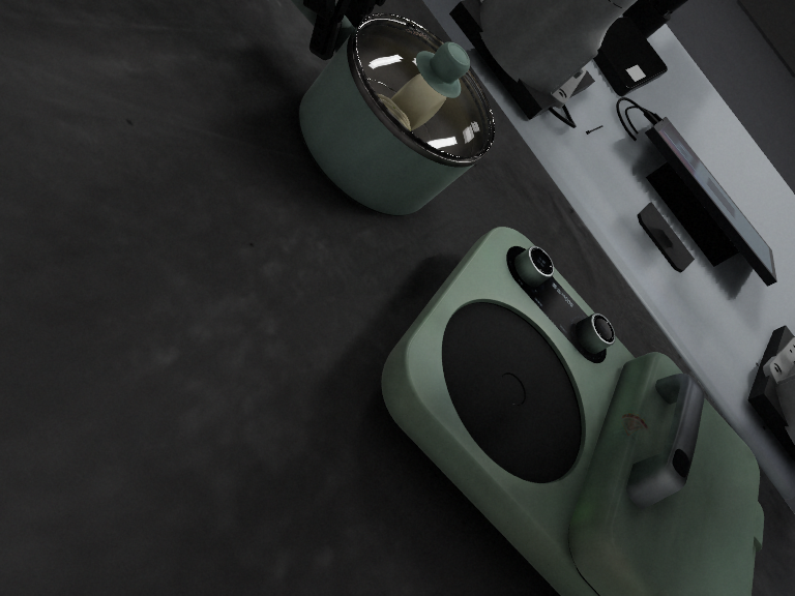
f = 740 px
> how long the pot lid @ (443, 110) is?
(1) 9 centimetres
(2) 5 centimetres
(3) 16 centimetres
3
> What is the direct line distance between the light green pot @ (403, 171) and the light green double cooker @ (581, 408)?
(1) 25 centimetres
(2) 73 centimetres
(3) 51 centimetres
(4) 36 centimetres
1
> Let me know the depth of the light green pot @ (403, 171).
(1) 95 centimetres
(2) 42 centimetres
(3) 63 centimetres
3
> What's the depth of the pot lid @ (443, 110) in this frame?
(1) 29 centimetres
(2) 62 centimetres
2
